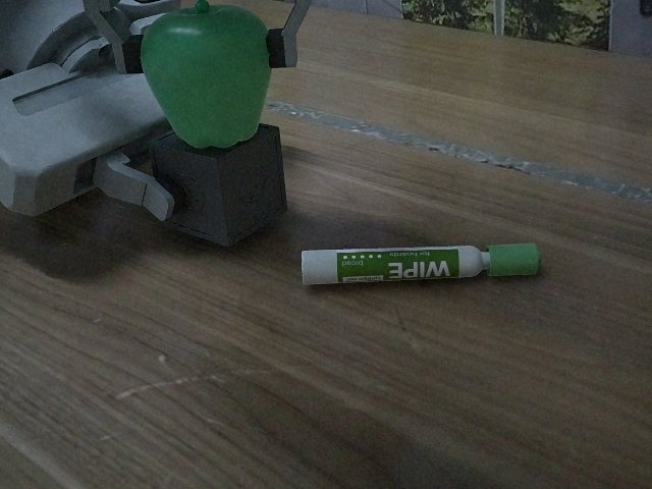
the green toy at (195, 88) / the green cap at (514, 264) distance: 18.7 centimetres
the green cap at (514, 264) depth: 44.2 centimetres
point (597, 218) z-depth: 50.0 centimetres
farther of point (443, 257) and point (522, 182): Point (522, 182)
distance point (395, 266) to point (597, 218): 13.8 centimetres
